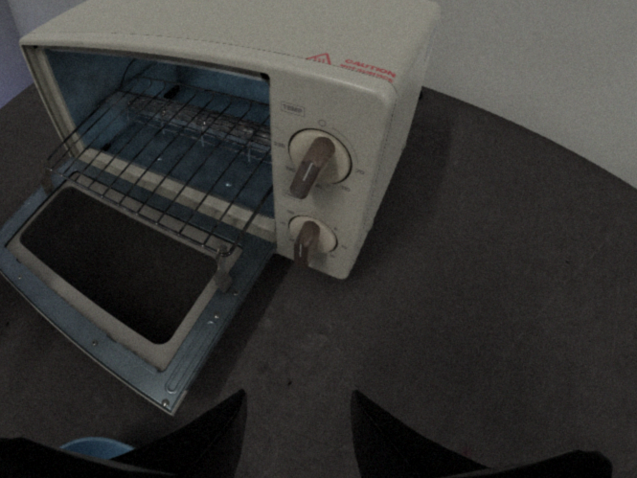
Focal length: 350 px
Input: Report the horizontal and vertical correction that brings the gripper in line with the surface at (576, 396). (Unit: m)
Output: Right 0.264 m / down 0.112 m.
Input: What's the tool-frame vertical offset between the gripper's line and the oven wire rack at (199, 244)? (Unit: m)
Output: Up 0.038 m.
Input: how much to nudge the hand left or right for the oven wire rack
(Unit: m)
Output: Left 0.076 m.
Input: Before approaching the surface at (249, 72), how far must I move horizontally and vertically to be lined up? (Unit: m)
Output: Left 0.032 m / up 0.144 m.
Input: Is the target, the surface at (243, 331), left or right of where the fingers are?
Output: Left.
Input: what's the forward distance to the oven wire rack from the fingertips along the gripper's pointing direction
(Unit: m)
Output: 0.138 m.
Input: How far does the hand have to reach forward to get level with the surface at (576, 396)? (Unit: m)
Output: 0.120 m.
